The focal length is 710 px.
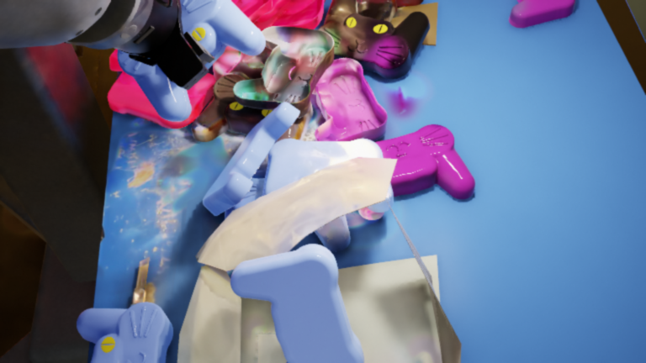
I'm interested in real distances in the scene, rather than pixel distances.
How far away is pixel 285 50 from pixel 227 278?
0.307 meters

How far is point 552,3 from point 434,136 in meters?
0.265

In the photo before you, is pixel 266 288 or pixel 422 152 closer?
pixel 266 288

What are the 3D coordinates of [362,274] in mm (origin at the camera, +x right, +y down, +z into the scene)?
(37, 88, 676)

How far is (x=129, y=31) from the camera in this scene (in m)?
0.498

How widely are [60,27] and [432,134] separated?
0.431 m

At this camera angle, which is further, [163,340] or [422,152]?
[422,152]

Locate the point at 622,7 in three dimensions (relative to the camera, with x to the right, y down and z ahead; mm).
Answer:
(666, -387, 1589)

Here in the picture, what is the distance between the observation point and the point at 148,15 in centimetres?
50.6

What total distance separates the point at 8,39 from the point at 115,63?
463mm

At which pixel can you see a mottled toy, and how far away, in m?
[309, 69], 0.801 m

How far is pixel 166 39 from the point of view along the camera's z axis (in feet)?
1.864

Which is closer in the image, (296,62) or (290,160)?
(290,160)

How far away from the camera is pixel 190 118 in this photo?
801 mm

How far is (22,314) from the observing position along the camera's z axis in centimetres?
121.5

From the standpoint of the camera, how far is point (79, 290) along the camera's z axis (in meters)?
1.059

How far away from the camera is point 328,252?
58.9 cm

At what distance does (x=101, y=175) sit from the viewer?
33.88 inches
